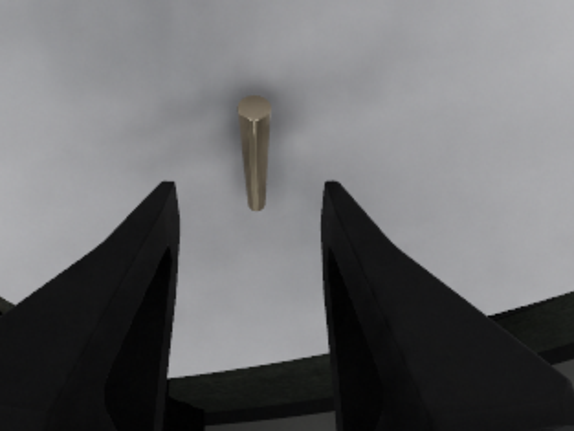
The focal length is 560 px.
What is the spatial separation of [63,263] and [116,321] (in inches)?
5.13

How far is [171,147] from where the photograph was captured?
143 mm

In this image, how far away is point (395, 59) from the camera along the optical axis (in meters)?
0.12

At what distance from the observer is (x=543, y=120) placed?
13.7 centimetres

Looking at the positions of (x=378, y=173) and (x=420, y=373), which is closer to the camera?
(x=420, y=373)

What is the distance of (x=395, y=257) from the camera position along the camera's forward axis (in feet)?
0.29

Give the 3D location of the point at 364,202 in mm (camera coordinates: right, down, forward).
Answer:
(23, -4, 166)

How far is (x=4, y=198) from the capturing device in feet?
0.53

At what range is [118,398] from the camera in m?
0.10

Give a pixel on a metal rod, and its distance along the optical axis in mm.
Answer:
(255, 120), 124 mm

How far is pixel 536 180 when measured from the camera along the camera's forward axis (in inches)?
6.28

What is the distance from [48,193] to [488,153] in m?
0.13

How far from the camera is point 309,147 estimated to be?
14.5 centimetres

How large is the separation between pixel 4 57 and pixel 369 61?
0.09 m

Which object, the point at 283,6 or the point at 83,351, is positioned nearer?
the point at 83,351

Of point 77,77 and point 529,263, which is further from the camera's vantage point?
point 529,263

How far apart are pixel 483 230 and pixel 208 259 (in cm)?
9.4

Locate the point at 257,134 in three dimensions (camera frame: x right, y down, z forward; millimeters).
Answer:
(-7, -19, 129)
